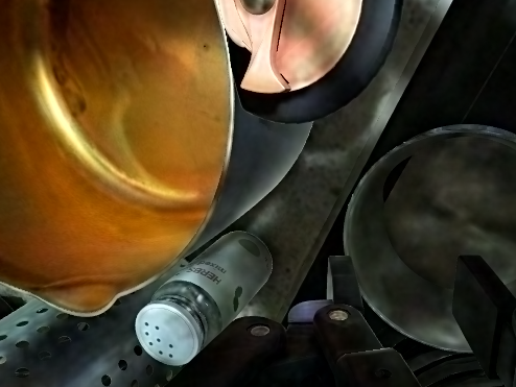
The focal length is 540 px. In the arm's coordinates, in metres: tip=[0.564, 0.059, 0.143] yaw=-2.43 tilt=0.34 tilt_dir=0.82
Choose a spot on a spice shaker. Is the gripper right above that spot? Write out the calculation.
Spice shaker: pixel (180, 307)
Going straight down, the gripper lands at: (437, 180)
Error right in the picture ≈ -0.125 m
Error up in the picture ≈ -0.072 m
Picture right, in the arm's axes = (cos(yaw), sin(yaw)) = (cos(-2.43), sin(-2.43)) = (-0.757, -0.653)
Picture up, in the arm's axes = (-sin(yaw), cos(yaw)) = (0.653, -0.757)
Move = error right * picture right + error up * picture up = -0.125 * (-0.757, -0.653) + (-0.072) * (0.653, -0.757) = (0.048, 0.136) m
Target = tip + move = (0.564, 0.059) + (0.048, 0.136) = (0.612, 0.195) m
Distance to move = sqrt(0.048^2 + 0.136^2) = 0.144 m
Lined up (within 0.02 m)? 0.144 >= 0.02, so no
